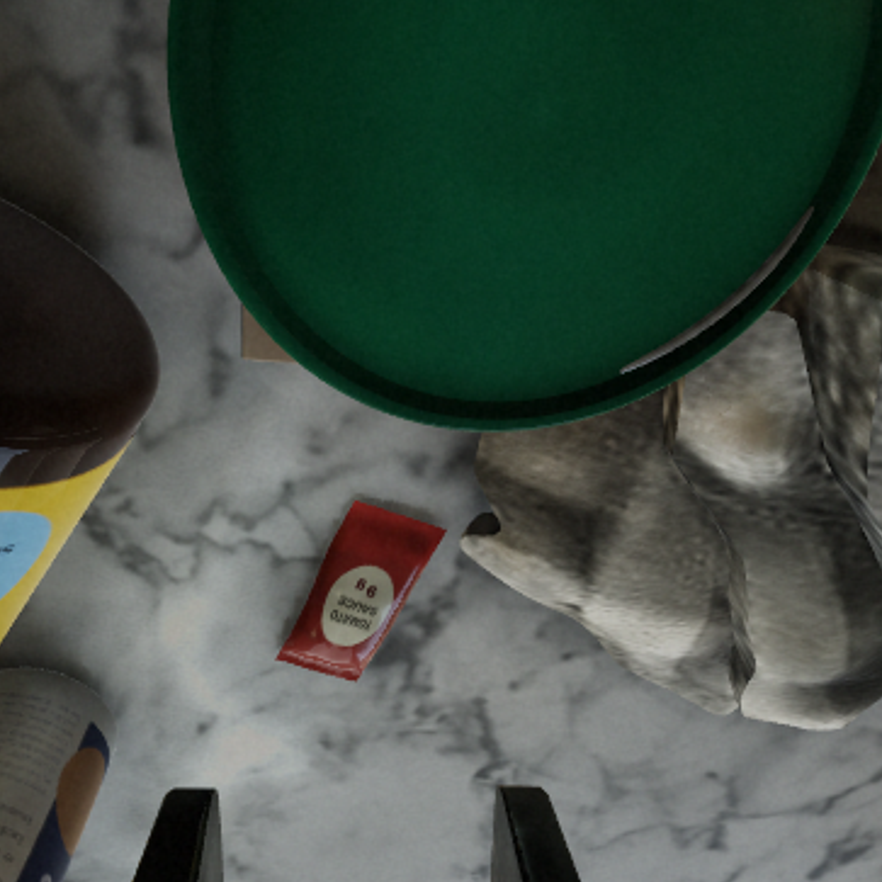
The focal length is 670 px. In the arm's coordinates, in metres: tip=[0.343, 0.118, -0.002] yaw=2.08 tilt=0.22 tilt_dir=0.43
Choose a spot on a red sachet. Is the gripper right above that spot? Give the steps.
Red sachet: at (385, 552)
Going straight down, the gripper lands at: (360, 480)
Offset right in the image ≈ 0.007 m
Offset up in the image ≈ -0.020 m
Image right, in the arm's axes = (cos(yaw), sin(yaw)) = (cos(2.08), sin(2.08)) = (-0.487, 0.873)
Image up, in the arm's axes = (-sin(yaw), cos(yaw)) = (-0.873, -0.487)
Move = offset right × image right + offset up × image up = 0.007 × (-0.487, 0.873) + (-0.020) × (-0.873, -0.487) = (0.014, 0.016) m
Target = tip + move = (0.343, 0.118) + (0.014, 0.016) = (0.357, 0.134) m
Distance to move = √(0.014² + 0.016²) = 0.021 m
Lined up (within 0.02 m)? 0.021 ≥ 0.02, so no
